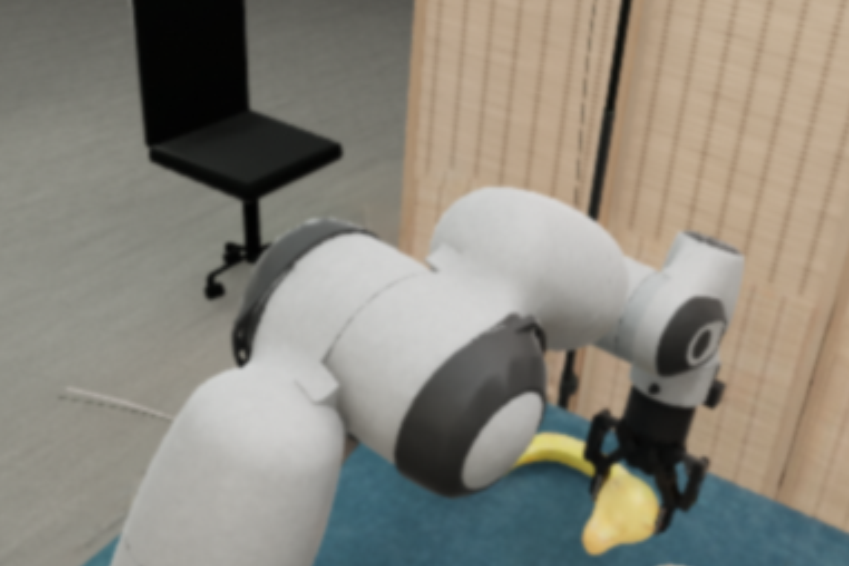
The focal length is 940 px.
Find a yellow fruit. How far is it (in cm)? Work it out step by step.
Position in the image: (636, 511)
Opposite edges: (611, 548), (639, 479)
Apparent size = sqrt((639 - 611)^2 + (548 - 479)^2) = 74 px
Physical size: about 8.0 cm
Depth = focal length * physical size / apparent size = 940 * 8.0 / 74 = 101.6 cm
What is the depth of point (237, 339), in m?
0.585
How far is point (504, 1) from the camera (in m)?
1.907
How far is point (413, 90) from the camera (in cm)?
208.6
